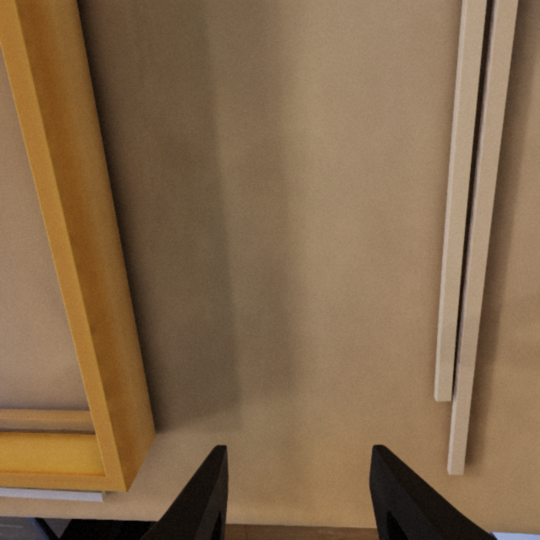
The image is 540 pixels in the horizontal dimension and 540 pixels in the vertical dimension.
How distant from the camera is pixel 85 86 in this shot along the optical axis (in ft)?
0.404

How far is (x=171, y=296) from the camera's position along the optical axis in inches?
5.98

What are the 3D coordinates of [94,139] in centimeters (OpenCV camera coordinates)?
(-5.9, -4.4, 12.8)

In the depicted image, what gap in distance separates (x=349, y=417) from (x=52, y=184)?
142 mm

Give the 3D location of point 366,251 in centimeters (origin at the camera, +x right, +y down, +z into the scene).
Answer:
(3.6, -0.7, 13.9)

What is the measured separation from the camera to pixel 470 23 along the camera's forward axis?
0.110 m

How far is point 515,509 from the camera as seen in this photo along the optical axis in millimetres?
171

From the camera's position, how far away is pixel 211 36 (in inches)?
4.75

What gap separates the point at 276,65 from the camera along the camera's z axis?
0.399ft

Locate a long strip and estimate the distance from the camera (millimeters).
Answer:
(472, 299), 136 millimeters

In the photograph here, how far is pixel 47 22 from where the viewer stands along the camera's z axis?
0.106m

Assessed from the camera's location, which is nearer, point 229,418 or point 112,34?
point 112,34

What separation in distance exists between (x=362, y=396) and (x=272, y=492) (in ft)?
0.225

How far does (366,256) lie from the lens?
13.9cm

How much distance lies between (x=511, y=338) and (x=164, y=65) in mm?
160

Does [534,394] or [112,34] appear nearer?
[112,34]

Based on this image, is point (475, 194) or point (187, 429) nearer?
point (475, 194)
